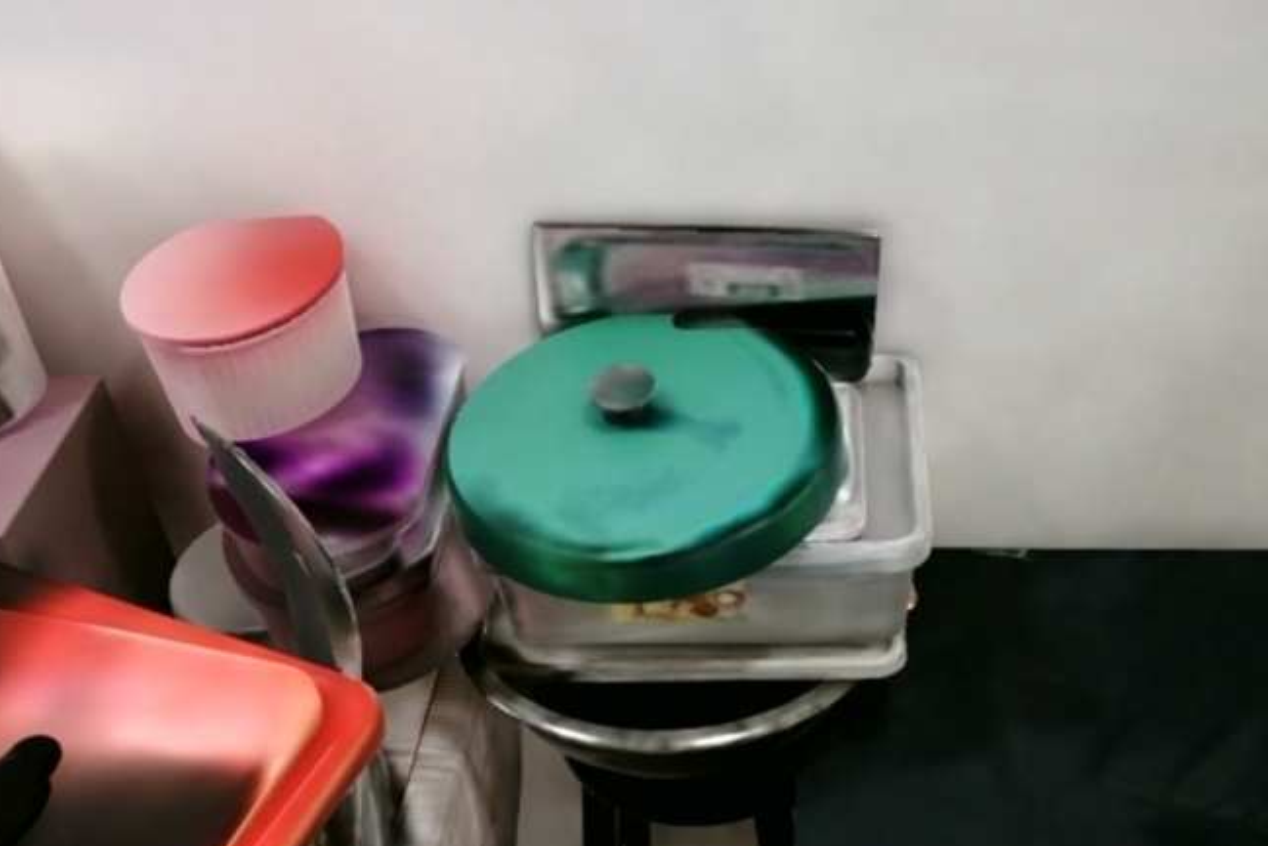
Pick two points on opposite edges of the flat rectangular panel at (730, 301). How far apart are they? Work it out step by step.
Physical size ≈ 33.3 cm
Edges: (537, 295), (877, 307)
Size in the image = √((877 - 537)² + (307 - 295)²) = 340 px
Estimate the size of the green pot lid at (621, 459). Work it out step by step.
Physical size ≈ 36.3 cm
Edges: (443, 459), (845, 459)
Size in the image = 845 - 443 = 402 px
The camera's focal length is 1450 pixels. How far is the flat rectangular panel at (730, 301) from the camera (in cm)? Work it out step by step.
Depth = focal length × physical size / size in the image = 1450 × 33.3 / 340 = 142.0 cm
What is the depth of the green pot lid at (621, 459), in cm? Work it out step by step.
Depth = focal length × physical size / size in the image = 1450 × 36.3 / 402 = 130.9 cm
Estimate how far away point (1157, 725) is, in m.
1.40
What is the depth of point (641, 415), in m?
1.32
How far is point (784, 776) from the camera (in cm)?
145.1
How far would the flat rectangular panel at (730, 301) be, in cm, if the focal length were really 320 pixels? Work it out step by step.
Depth = focal length × physical size / size in the image = 320 × 33.3 / 340 = 31.3 cm
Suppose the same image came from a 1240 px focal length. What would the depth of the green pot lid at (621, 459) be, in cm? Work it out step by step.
Depth = focal length × physical size / size in the image = 1240 × 36.3 / 402 = 112.0 cm
